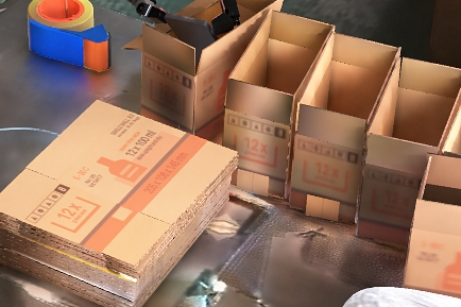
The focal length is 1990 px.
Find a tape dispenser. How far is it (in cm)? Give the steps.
Pixel: (70, 16)
Opposite edges: (27, 16), (111, 39)
Span in the image = √((111 − 27)² + (39 − 16)²) = 87 px
Actual span ≈ 15.1 cm
Distance from the camera = focal length × actual span ÷ span in the image = 1990 × 15.1 ÷ 87 = 345.4 cm
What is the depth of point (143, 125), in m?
3.087
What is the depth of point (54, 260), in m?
2.907
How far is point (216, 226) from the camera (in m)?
3.066
